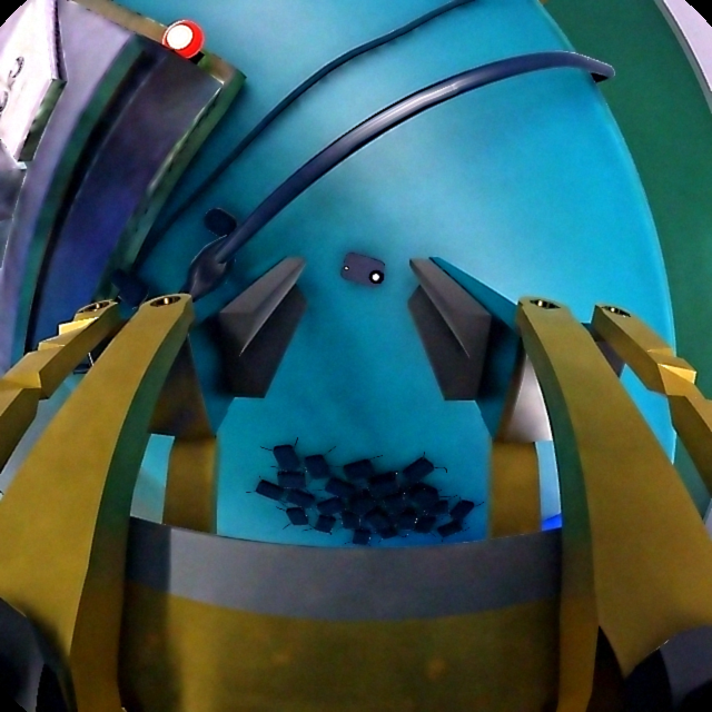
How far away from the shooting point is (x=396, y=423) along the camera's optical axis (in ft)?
0.61

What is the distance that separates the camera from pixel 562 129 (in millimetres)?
113

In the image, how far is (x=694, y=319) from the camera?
2.911ft

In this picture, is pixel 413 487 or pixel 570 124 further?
pixel 413 487

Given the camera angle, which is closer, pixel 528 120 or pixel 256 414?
pixel 528 120

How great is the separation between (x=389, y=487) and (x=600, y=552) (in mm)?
201

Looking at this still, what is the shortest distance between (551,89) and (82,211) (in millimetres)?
208

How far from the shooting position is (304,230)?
14.2cm

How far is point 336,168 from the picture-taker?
0.13 meters

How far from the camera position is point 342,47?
0.10 m

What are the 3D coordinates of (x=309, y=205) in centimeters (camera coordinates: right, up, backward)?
(-2.0, 6.7, -13.6)

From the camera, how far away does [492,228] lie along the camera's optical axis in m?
0.14

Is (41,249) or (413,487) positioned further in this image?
(413,487)

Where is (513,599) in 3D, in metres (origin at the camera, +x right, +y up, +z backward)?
(0.009, -0.014, -0.014)

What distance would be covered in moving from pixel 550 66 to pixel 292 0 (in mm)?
118

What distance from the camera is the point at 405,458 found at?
7.81 inches

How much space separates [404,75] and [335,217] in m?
0.07
